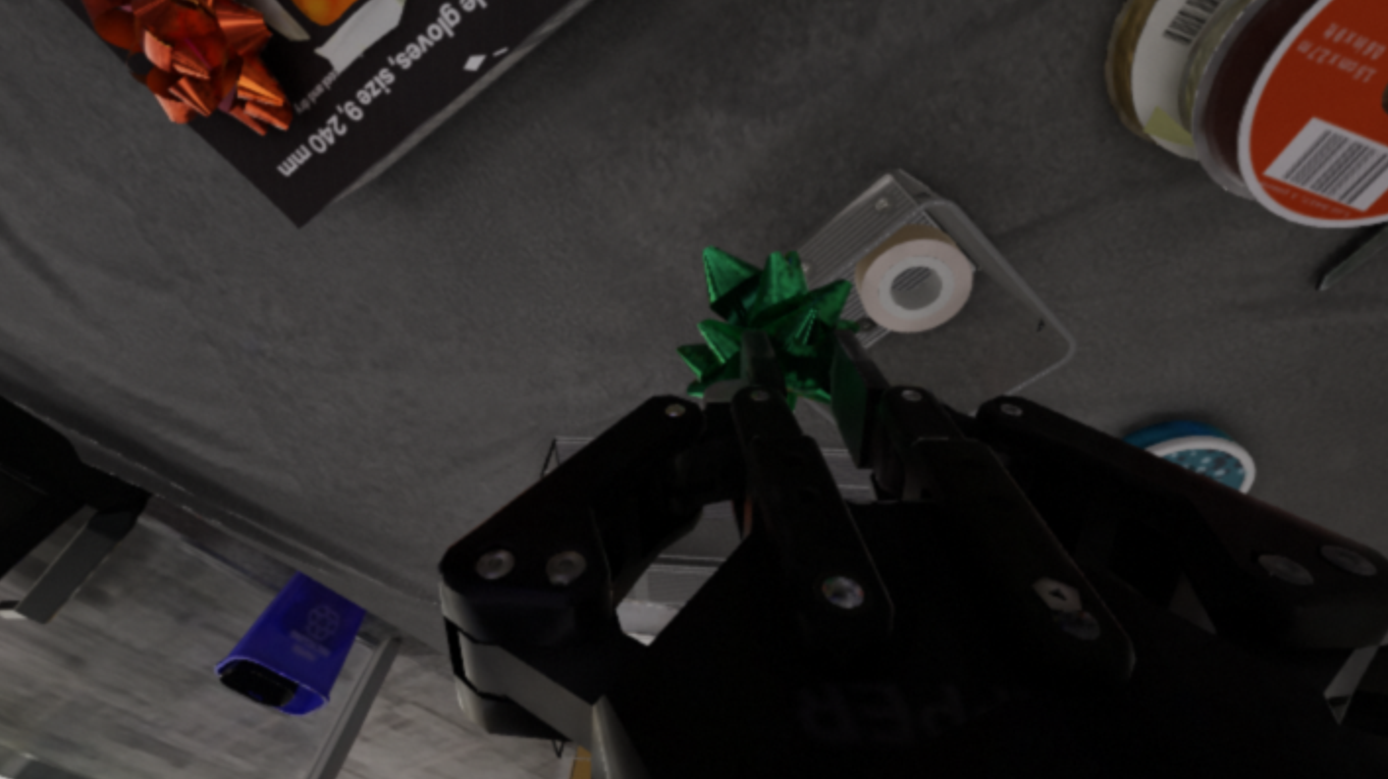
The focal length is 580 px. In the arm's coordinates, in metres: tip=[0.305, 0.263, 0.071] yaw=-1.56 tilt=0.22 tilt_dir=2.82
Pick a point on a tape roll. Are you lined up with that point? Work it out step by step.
Tape roll: pixel (939, 299)
Going straight down, the gripper lands at: (792, 336)
Offset right in the picture ≈ 0.086 m
Offset up in the picture ≈ -0.046 m, after correcting for the viewing angle (in raw pixels, the point is above the landing spot)
Picture right, in the arm's axes = (cos(yaw), sin(yaw)) = (cos(-1.56), sin(-1.56)) = (0.011, -1.000)
Picture up, in the arm's axes = (-sin(yaw), cos(yaw)) = (1.000, 0.011)
Move = offset right × picture right + offset up × picture up = 0.086 × (0.011, -1.000) + (-0.046) × (1.000, 0.011) = (-0.045, -0.087) m
Goal = tip + move = (0.305, 0.263) + (-0.045, -0.087) = (0.260, 0.176) m
Distance to move = √((-0.045)² + (-0.087)²) = 0.098 m
Lined up (within 0.02 m)? 0.098 ≥ 0.02, so no
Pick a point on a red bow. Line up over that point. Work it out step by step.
Red bow: pixel (161, 28)
Going straight down, the gripper lands at: (792, 336)
Offset right in the picture ≈ -0.207 m
Offset up in the picture ≈ 0.079 m
Picture right, in the arm's axes = (cos(yaw), sin(yaw)) = (cos(-1.56), sin(-1.56)) = (0.011, -1.000)
Picture up, in the arm's axes = (-sin(yaw), cos(yaw)) = (1.000, 0.011)
Move = offset right × picture right + offset up × picture up = -0.207 × (0.011, -1.000) + 0.079 × (1.000, 0.011) = (0.077, 0.208) m
Goal = tip + move = (0.305, 0.263) + (0.077, 0.208) = (0.382, 0.471) m
Distance to move = √(0.077² + 0.208²) = 0.222 m
Lined up to begin with (within 0.02 m)? 0.222 ≥ 0.02, so no
